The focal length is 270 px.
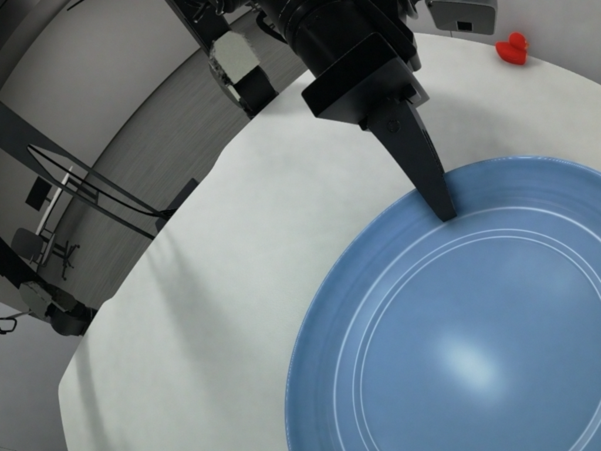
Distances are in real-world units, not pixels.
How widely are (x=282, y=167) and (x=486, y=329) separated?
0.298 m

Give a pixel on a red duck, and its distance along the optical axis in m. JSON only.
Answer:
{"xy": [512, 53], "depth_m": 0.225}

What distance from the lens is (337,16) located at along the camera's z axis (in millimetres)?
119

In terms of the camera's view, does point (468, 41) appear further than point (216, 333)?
Yes

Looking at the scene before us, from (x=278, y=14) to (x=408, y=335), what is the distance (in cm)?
21.1

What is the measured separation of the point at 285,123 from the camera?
1.286ft

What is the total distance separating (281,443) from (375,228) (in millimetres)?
198

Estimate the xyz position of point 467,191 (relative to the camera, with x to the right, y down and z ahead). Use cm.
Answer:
(9.5, -1.9, 13.1)

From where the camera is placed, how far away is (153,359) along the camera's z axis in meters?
0.293

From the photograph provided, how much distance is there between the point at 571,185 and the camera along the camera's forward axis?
0.253 ft

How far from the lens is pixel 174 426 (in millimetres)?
228

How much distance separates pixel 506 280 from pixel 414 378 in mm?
65

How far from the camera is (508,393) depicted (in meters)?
0.069

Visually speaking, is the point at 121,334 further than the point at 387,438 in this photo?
Yes

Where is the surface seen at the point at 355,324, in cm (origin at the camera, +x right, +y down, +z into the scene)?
(3.4, 6.0, 15.2)

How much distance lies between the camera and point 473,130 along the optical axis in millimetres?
232

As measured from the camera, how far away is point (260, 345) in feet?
0.774
